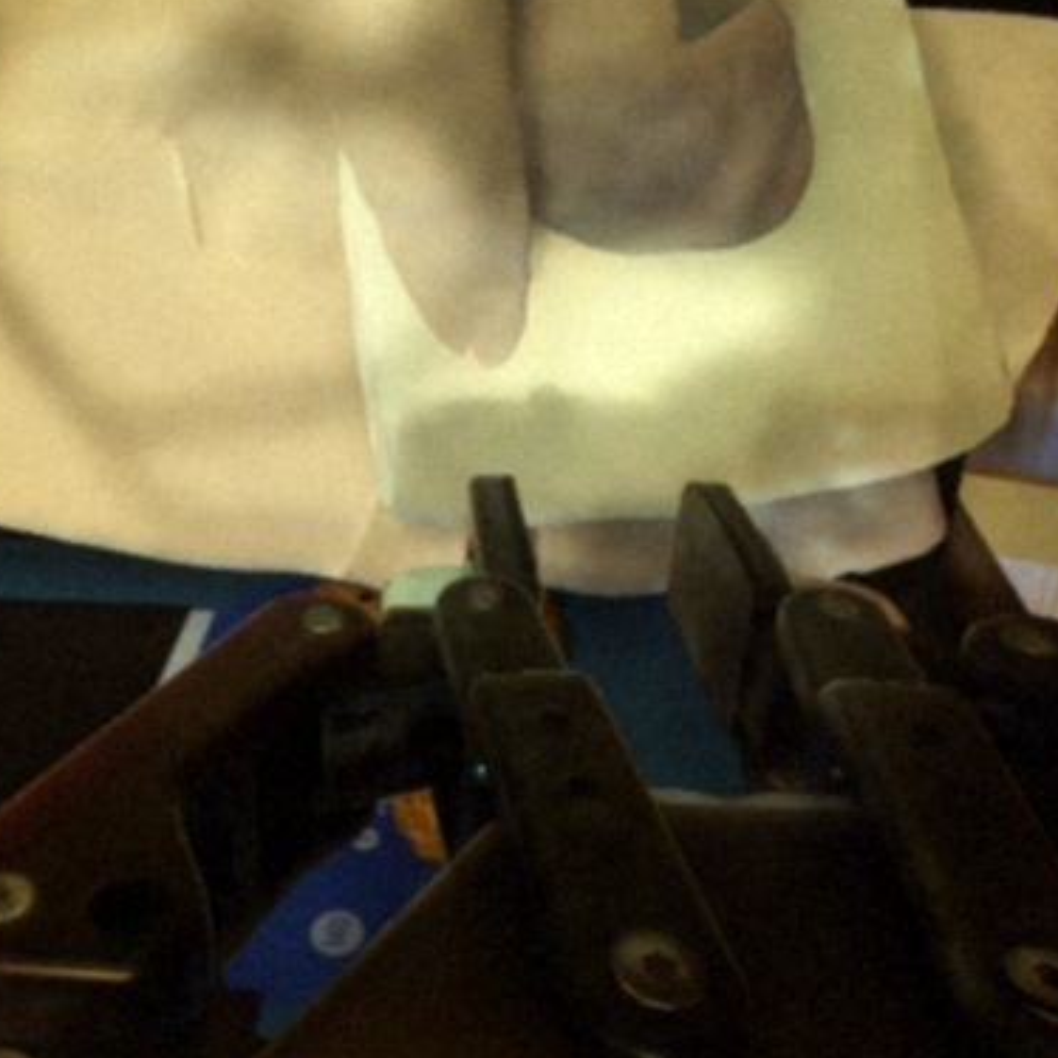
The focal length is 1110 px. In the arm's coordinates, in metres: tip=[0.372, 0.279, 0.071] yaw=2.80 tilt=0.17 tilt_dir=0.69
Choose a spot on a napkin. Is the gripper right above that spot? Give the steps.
Napkin: at (937, 193)
Where the gripper would land: (577, 358)
Gap right in the image ≈ 0.061 m
Gap up in the image ≈ 0.037 m
Image right, in the arm's axes = (cos(yaw), sin(yaw)) = (cos(2.80), sin(2.80)) = (-0.942, 0.335)
Image up, in the arm's axes = (-sin(yaw), cos(yaw)) = (-0.335, -0.942)
Move = gap right × image right + gap up × image up = 0.061 × (-0.942, 0.335) + 0.037 × (-0.335, -0.942) = (-0.070, -0.014) m
Goal = tip + move = (0.372, 0.279) + (-0.070, -0.014) = (0.302, 0.265) m
Distance to move = √((-0.070)² + (-0.014)²) = 0.071 m
Lined up (within 0.02 m)? 0.071 ≥ 0.02, so no
